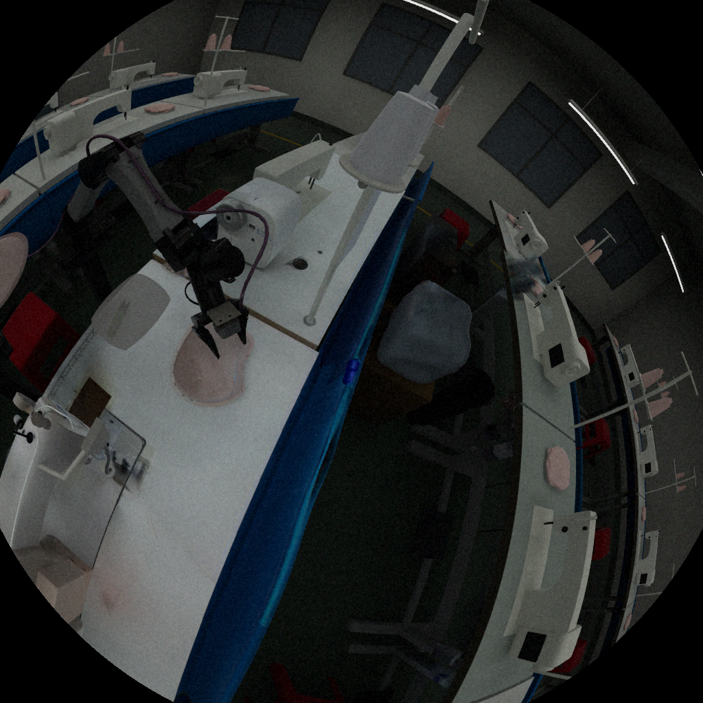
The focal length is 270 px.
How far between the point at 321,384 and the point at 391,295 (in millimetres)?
667

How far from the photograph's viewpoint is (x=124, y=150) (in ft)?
0.810

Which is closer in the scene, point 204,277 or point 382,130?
point 382,130

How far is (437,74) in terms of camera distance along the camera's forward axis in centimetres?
19.8

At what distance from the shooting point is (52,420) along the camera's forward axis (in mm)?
193

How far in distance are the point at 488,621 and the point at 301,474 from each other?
30.72 inches

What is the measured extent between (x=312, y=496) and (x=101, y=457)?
1.487 ft

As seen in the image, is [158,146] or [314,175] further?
[158,146]

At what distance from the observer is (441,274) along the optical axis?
3.735 feet

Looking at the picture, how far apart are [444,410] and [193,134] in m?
2.265

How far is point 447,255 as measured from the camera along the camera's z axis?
3.757 ft

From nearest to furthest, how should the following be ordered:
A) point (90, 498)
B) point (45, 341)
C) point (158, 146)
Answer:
point (90, 498) → point (45, 341) → point (158, 146)

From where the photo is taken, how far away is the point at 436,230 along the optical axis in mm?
1234

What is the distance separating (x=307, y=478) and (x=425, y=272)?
0.980m

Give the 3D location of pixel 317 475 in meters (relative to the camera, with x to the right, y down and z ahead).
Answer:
(-0.070, 0.257, 0.520)

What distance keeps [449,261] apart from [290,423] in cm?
95.1

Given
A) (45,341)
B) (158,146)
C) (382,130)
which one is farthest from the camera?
(158,146)

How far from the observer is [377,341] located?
1.111m

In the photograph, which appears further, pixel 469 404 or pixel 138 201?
pixel 469 404

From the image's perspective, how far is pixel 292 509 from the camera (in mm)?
548

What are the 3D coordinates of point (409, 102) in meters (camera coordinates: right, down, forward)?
(0.058, -0.249, 0.186)

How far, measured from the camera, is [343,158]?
26.7 centimetres

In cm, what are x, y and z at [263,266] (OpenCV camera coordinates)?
(-22.8, -22.3, 65.8)
